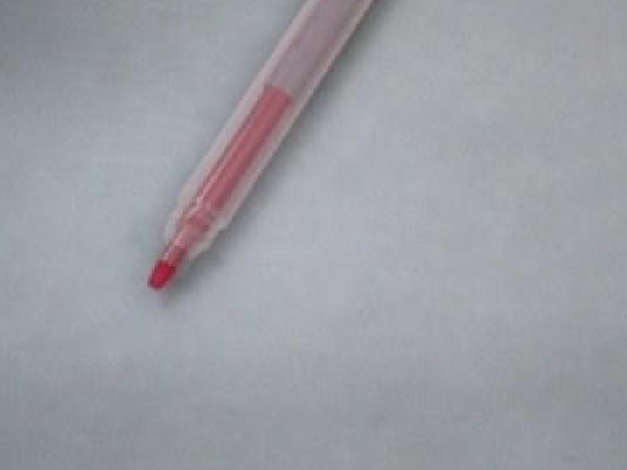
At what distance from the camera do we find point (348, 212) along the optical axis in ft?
1.113

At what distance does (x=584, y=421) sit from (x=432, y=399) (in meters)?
0.029

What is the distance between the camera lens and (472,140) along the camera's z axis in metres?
0.343

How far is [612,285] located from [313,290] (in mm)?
58

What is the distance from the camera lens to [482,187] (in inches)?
13.37

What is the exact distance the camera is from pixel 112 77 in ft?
1.153

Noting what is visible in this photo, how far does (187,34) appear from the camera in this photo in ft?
1.162

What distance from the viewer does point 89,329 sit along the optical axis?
1.093 ft

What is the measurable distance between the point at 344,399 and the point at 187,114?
6.7cm

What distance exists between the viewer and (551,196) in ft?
1.110

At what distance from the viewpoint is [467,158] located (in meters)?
0.342

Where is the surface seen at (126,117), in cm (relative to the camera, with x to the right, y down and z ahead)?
(-3.7, -2.3, 34.8)

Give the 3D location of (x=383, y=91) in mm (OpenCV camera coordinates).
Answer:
(14, -29, 348)

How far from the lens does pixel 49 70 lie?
0.353 meters

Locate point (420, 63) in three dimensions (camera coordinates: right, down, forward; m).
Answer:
(0.022, -0.035, 0.350)
